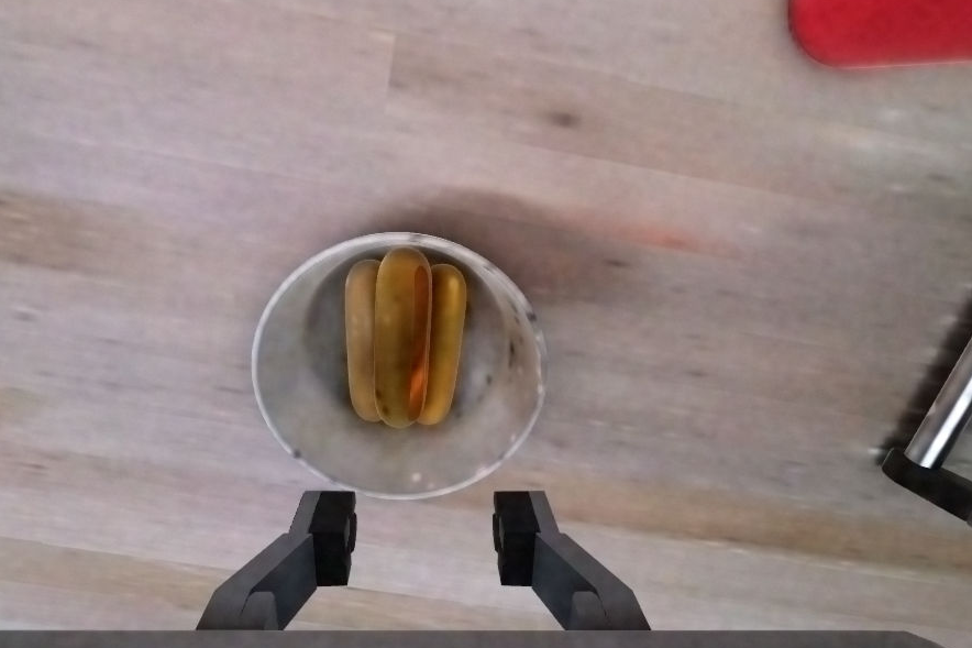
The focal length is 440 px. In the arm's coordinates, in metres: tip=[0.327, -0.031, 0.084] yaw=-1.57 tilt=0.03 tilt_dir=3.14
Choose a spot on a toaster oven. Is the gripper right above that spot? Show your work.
Toaster oven: at (961, 500)
Going straight down, the gripper lands at: (425, 396)
Error right in the picture: about 0.246 m
Error up in the picture: about -0.053 m
Picture right, in the arm's axes = (cos(yaw), sin(yaw)) = (cos(-1.57), sin(-1.57)) = (0.001, -1.000)
Picture up, in the arm's axes = (-sin(yaw), cos(yaw)) = (1.000, 0.001)
Move = error right * picture right + error up * picture up = 0.246 * (0.001, -1.000) + (-0.053) * (1.000, 0.001) = (-0.053, -0.246) m
Goal = tip + move = (0.327, -0.031) + (-0.053, -0.246) = (0.274, -0.277) m
Length of the move = sqrt((-0.053)^2 + (-0.246)^2) = 0.252 m
Lined up (within 0.02 m)? 0.252 >= 0.02, so no
